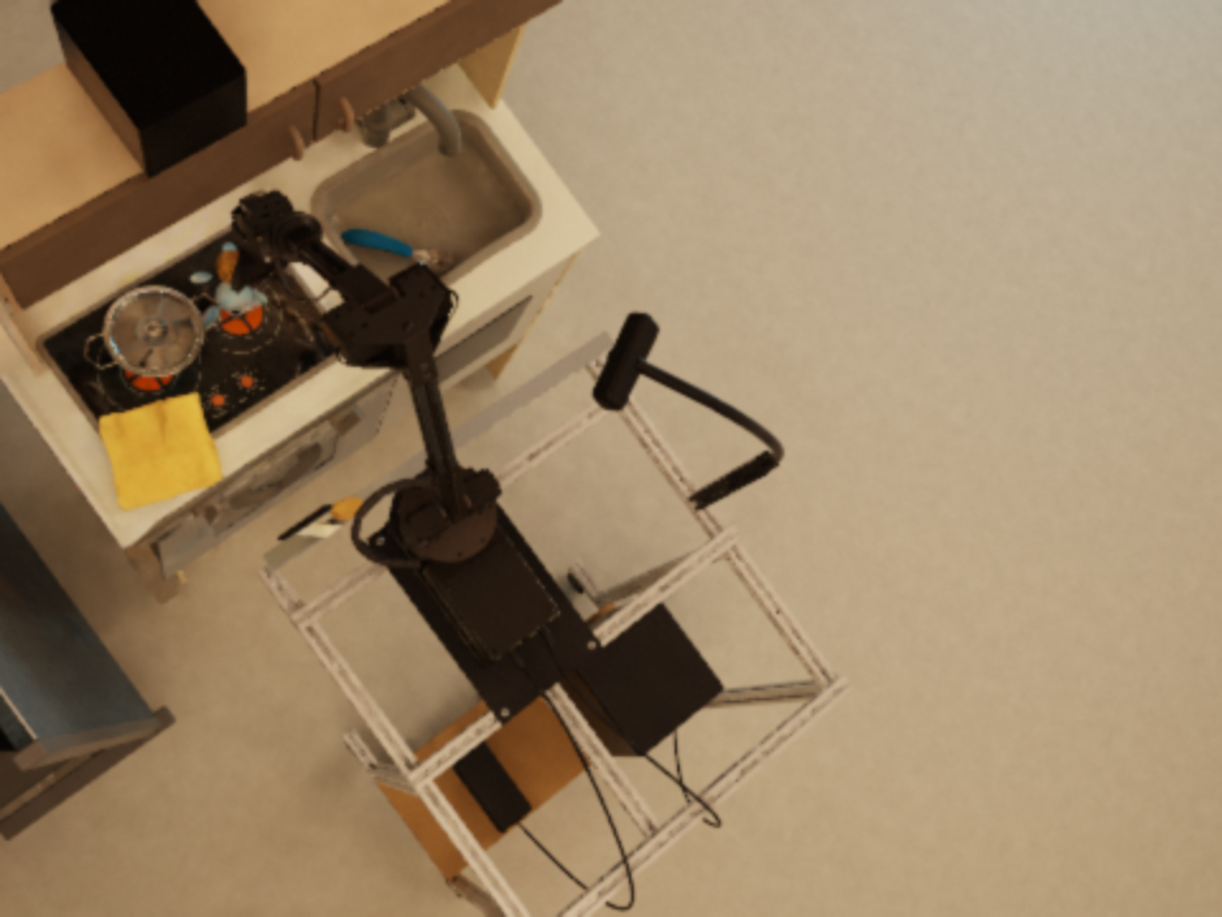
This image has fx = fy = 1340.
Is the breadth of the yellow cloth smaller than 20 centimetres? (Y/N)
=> Y
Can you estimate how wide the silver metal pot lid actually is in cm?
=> 8
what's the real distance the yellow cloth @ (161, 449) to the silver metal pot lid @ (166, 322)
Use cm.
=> 14
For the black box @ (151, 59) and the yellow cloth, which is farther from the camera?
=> yellow cloth
